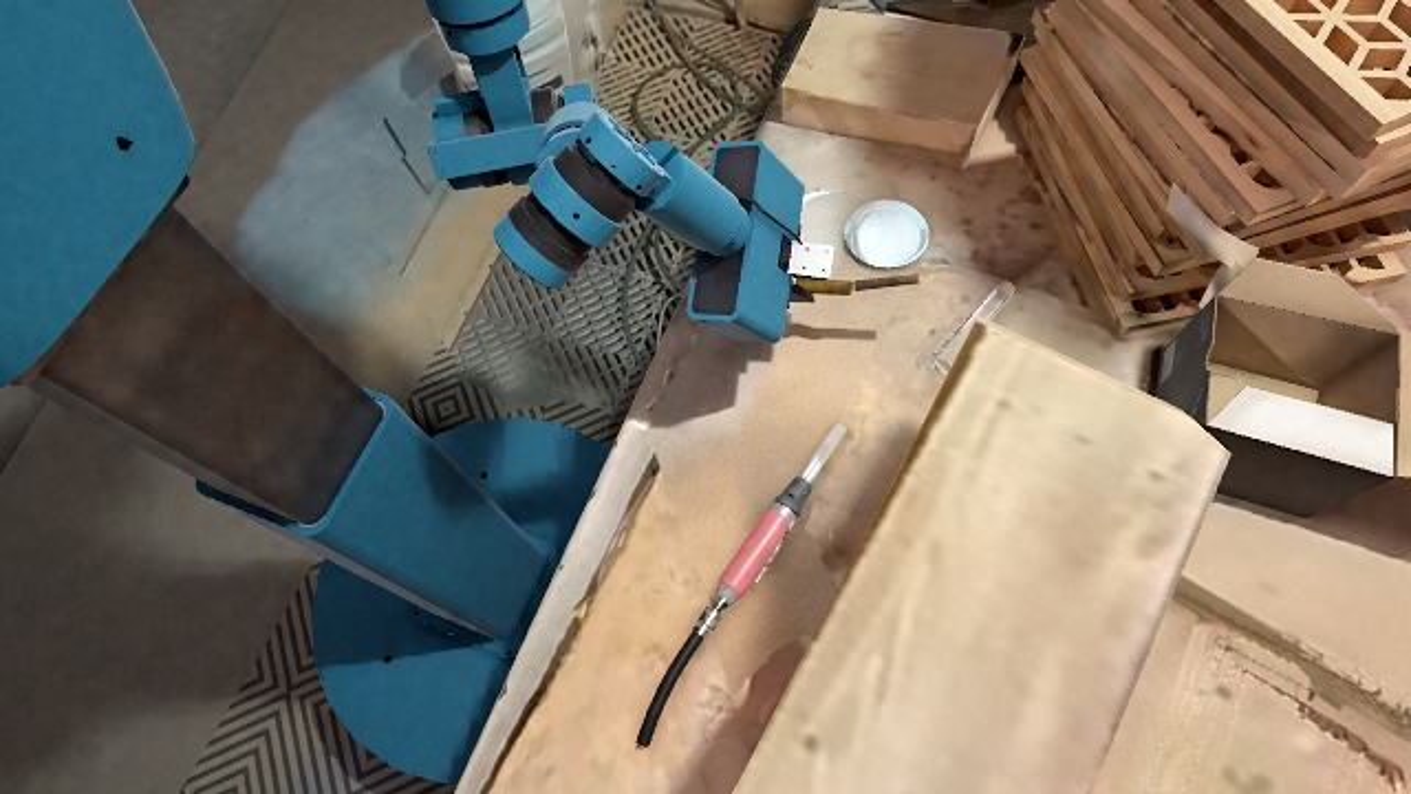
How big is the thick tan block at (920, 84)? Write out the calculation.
True size: about 22.6 cm
Edges: (796, 55), (998, 102)
Apparent size = sqrt((998 - 796)^2 + (102 - 55)^2) = 207 px
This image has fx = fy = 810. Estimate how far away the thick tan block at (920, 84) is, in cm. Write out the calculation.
Distance from the camera = focal length * true size / apparent size = 810 * 22.6 / 207 = 88.4 cm
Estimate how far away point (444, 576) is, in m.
0.943
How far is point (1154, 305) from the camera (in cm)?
79.3
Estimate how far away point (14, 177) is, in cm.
37.3
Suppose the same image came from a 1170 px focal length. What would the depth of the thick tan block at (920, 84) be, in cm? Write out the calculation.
Distance from the camera = focal length * true size / apparent size = 1170 * 22.6 / 207 = 127.7 cm
